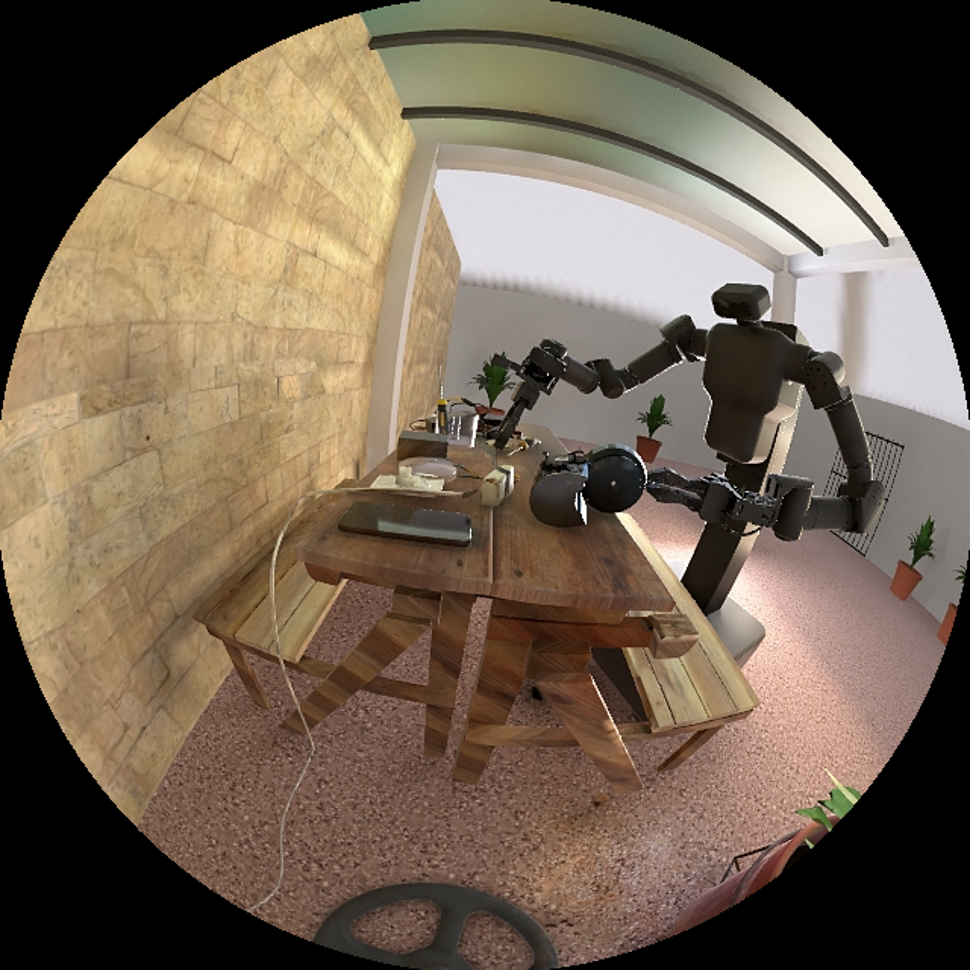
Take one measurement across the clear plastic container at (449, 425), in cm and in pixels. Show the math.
Real size ≈ 10.6 cm
Edges: (435, 425), (475, 431)
Size in pixels = √((475 - 435)² + (431 - 425)²) = 40 px
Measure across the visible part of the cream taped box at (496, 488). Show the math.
Real size ≈ 6.1 cm
Edges: (496, 468), (496, 505)
Size in pixels = 505 - 468 = 37 px
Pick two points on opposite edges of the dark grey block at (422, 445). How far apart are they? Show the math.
Real size ≈ 10.8 cm
Edges: (397, 445), (448, 445)
Size in pixels = 448 - 397 = 51 px
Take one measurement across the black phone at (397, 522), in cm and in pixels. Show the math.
Real size ≈ 17.3 cm
Edges: (342, 516), (470, 531)
Size in pixels = √((470 - 342)² + (531 - 516)²) = 129 px
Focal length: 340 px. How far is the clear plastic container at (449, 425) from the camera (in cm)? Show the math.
Depth = focal length · real size / size in pixels = 340 · 10.6 / 40 = 90.1 cm
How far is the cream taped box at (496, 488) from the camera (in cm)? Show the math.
Depth = focal length · real size / size in pixels = 340 · 6.1 / 37 = 56.1 cm
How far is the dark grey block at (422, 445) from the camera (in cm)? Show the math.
Depth = focal length · real size / size in pixels = 340 · 10.8 / 51 = 72.0 cm
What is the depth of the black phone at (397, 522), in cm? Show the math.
Depth = focal length · real size / size in pixels = 340 · 17.3 / 129 = 45.6 cm
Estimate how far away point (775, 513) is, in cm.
47.6
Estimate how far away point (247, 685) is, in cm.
66.9
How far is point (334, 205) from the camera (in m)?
0.93
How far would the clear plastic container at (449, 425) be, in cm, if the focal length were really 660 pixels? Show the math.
Depth = focal length · real size / size in pixels = 660 · 10.6 / 40 = 174.9 cm
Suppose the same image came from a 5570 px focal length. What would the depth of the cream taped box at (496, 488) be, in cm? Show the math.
Depth = focal length · real size / size in pixels = 5570 · 6.1 / 37 = 918.3 cm
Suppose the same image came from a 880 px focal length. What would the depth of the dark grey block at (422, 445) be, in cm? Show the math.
Depth = focal length · real size / size in pixels = 880 · 10.8 / 51 = 186.4 cm
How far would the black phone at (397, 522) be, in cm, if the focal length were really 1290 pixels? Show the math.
Depth = focal length · real size / size in pixels = 1290 · 17.3 / 129 = 173.0 cm
